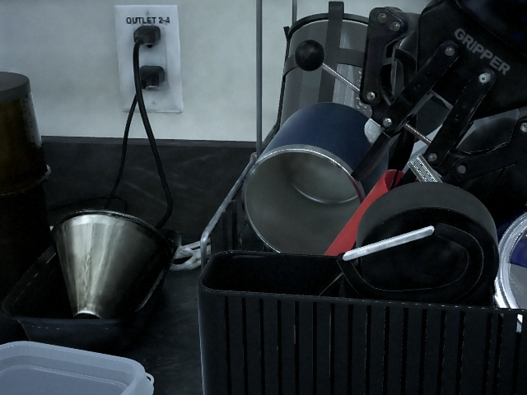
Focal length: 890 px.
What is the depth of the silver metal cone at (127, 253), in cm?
80.0
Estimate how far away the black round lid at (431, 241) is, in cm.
48.5
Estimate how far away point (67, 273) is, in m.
0.794
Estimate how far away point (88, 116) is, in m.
0.997
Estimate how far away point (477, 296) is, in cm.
50.7
